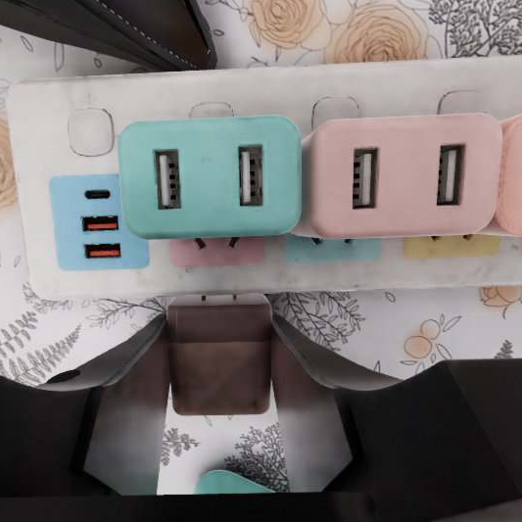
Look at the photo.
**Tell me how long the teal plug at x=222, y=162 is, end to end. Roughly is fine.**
4cm end to end.

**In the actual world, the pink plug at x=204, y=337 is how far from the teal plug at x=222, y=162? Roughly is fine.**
I'd say 7cm.

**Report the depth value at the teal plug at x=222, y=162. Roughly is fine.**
Around 7cm.

